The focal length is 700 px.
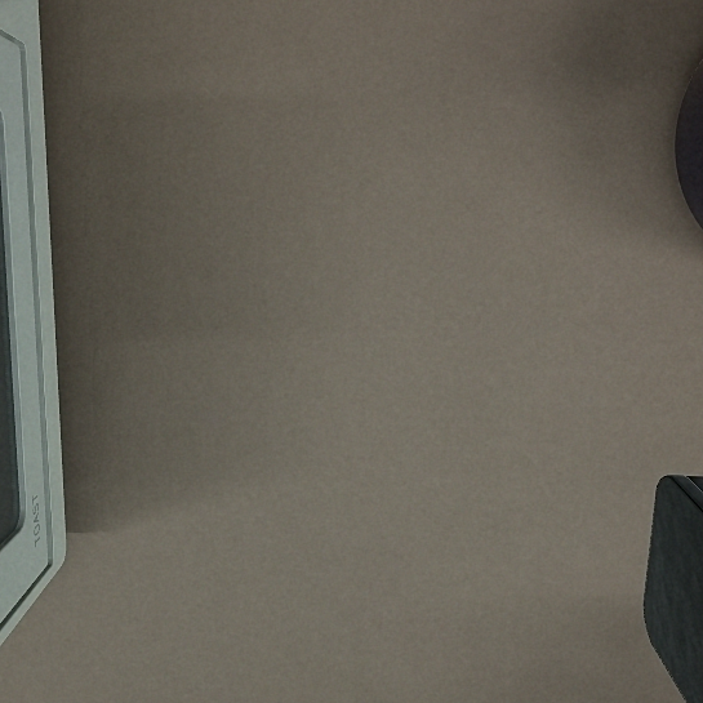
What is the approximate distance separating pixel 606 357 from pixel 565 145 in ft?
0.431

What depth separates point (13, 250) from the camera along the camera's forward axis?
1.140 ft

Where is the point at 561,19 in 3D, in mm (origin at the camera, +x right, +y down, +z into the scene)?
(122, -192, 392)

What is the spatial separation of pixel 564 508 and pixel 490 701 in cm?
13.7

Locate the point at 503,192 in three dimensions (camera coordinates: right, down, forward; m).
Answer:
(0.091, -0.095, 0.410)

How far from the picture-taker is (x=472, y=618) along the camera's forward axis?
1.504 ft

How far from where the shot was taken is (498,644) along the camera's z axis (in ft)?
1.515

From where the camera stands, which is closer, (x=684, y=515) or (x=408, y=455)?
(x=684, y=515)

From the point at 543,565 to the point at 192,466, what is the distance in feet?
0.755

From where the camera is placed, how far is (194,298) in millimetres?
420

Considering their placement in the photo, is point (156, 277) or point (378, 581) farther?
point (378, 581)

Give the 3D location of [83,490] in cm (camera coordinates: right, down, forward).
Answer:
(-16.8, 8.6, 44.2)

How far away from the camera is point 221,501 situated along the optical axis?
0.444m

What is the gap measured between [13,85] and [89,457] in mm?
221

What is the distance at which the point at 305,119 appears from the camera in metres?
0.401

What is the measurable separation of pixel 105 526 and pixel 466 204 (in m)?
0.300

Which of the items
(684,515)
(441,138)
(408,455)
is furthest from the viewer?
(408,455)

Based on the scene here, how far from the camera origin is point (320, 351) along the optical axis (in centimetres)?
42.7

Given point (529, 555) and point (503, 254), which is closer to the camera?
point (503, 254)

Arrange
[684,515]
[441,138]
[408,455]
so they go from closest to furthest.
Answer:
[684,515]
[441,138]
[408,455]

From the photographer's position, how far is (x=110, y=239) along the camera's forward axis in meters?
0.414

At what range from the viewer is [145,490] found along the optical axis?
442 millimetres

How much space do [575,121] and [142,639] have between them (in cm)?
42.0
